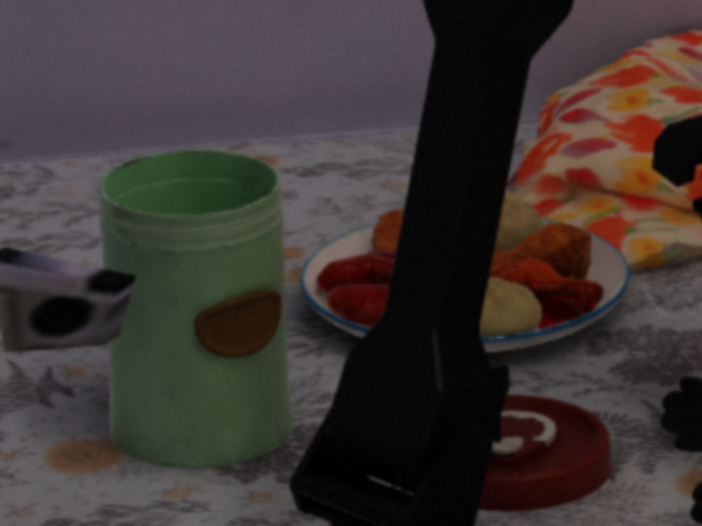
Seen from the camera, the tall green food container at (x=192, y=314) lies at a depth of 2.40 m.
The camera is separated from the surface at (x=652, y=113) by 2.78 m.
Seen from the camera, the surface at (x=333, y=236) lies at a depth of 2.75 m.
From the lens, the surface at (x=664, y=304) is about 2.63 m away.
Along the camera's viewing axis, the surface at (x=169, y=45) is 2.92 m out.
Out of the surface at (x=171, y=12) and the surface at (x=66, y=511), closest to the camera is the surface at (x=66, y=511).
